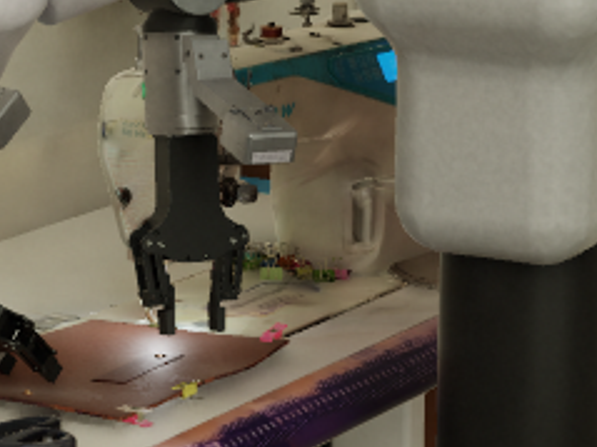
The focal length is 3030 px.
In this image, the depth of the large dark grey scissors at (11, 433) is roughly seven feet.
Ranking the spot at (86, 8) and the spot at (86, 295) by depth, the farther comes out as the spot at (86, 295).
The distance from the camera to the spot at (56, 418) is seven feet.
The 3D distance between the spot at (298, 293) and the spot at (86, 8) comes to three feet.
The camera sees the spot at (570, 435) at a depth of seven feet.
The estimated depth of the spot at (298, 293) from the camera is nine feet.
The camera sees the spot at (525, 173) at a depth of seven feet.
